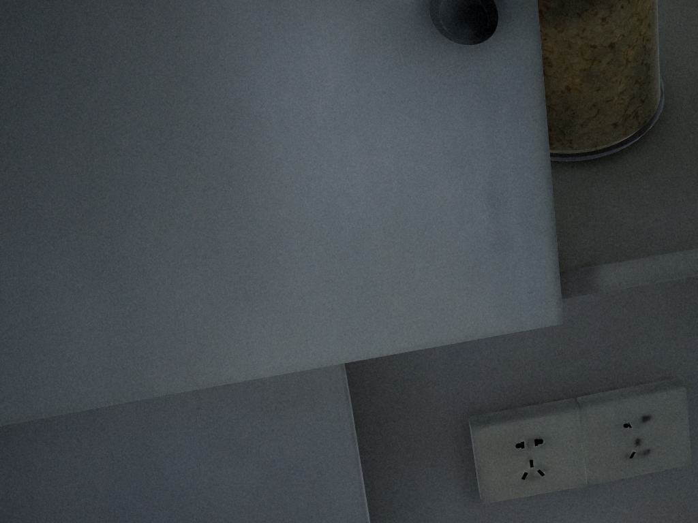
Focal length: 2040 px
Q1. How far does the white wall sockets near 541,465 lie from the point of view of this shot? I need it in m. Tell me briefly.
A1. Looks like 1.6 metres.

